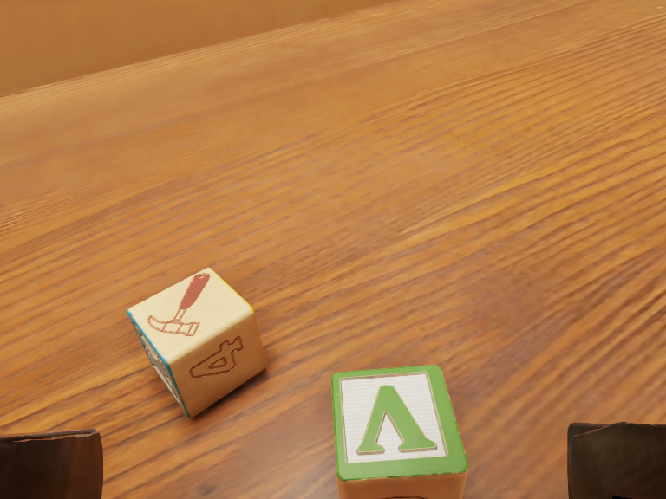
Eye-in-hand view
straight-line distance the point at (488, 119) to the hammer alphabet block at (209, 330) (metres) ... 0.24
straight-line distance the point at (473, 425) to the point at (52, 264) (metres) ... 0.19
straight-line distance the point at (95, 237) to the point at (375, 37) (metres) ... 0.35
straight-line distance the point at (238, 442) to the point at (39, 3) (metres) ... 0.44
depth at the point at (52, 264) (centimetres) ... 22
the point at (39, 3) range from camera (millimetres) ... 407
